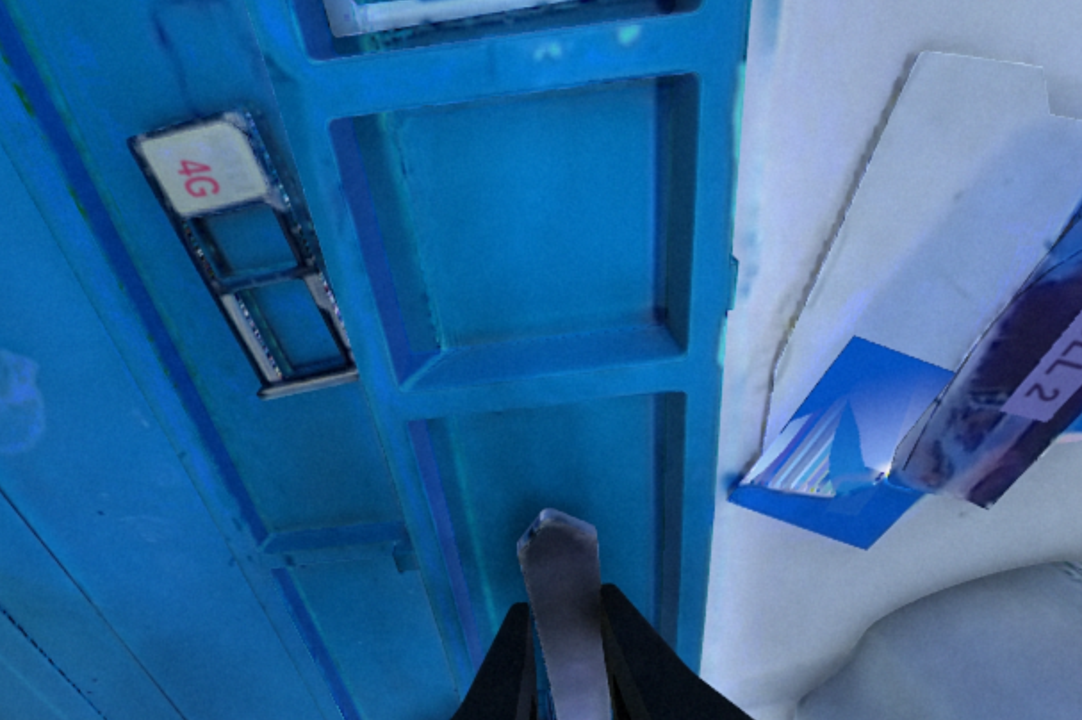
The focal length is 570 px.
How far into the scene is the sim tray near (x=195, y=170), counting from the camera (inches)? 2.8
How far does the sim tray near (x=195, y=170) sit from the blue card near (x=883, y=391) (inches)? 4.2
